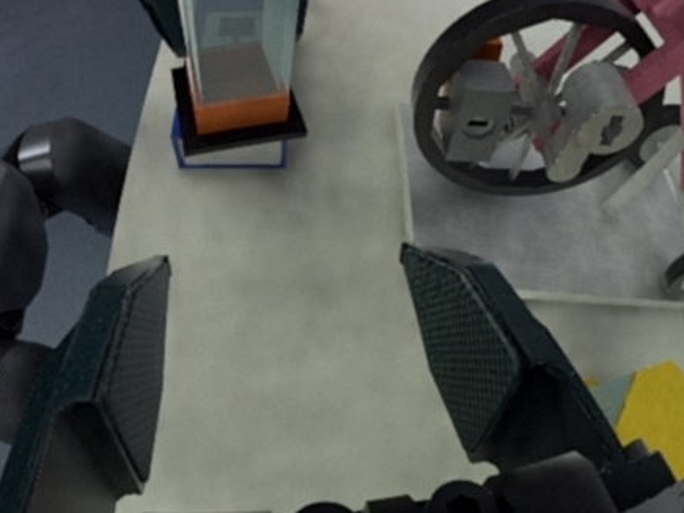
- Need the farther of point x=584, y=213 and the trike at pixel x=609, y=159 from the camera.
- Point x=584, y=213.
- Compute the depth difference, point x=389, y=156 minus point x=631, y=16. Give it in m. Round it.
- 0.13 metres.
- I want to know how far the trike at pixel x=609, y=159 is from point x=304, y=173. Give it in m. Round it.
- 0.18 metres.
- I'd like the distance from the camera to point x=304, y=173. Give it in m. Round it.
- 0.25 metres.
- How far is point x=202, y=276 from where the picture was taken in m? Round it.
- 0.21 metres.
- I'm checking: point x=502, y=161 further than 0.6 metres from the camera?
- No.
